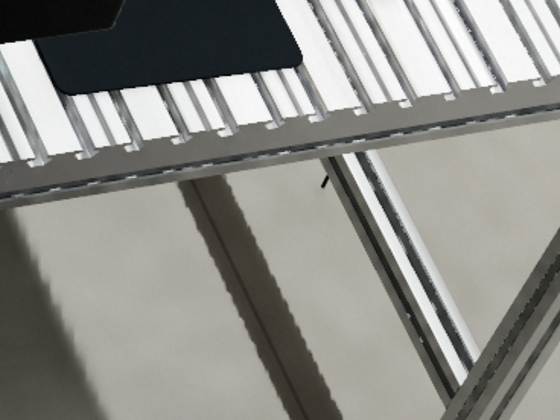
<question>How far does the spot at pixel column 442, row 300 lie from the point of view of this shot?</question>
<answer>354 cm</answer>
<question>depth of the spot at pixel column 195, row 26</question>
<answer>287 cm</answer>
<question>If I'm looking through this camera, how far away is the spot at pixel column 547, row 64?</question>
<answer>297 cm</answer>
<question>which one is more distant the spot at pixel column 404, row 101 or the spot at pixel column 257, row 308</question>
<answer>The spot at pixel column 257, row 308</answer>
